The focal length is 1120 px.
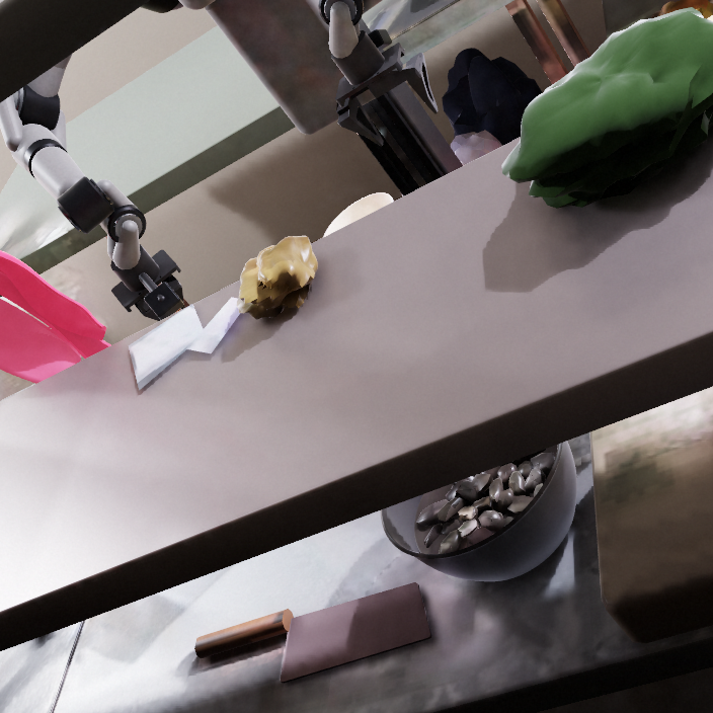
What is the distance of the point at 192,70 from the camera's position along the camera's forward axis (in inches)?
113.26

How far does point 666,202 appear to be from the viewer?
0.79m

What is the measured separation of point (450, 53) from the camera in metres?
3.29

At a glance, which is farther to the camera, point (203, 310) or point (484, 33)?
point (484, 33)

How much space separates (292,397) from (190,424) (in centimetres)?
11.9

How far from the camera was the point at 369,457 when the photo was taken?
795 mm

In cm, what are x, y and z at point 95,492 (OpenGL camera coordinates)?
(-23.3, -12.2, -100.2)

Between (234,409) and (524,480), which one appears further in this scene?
(524,480)

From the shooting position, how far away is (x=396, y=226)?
1.01 meters

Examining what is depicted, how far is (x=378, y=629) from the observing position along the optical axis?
110.7 centimetres

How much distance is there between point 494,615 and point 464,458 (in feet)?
1.05

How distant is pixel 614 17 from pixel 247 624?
185.5cm

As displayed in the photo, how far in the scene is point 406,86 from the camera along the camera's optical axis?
2.09 metres

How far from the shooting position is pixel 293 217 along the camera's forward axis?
3.73 meters

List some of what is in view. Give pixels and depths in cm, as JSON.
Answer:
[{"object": "greens", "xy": [650, 83], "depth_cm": 81.4}, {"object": "knife", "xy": [366, 628], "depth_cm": 111.8}, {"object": "white paper slips", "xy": [147, 352], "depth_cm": 113.3}]

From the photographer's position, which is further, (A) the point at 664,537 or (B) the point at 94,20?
(A) the point at 664,537

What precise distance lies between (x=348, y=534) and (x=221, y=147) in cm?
134.2

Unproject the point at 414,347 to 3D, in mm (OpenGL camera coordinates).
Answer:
(45, 6, -857)
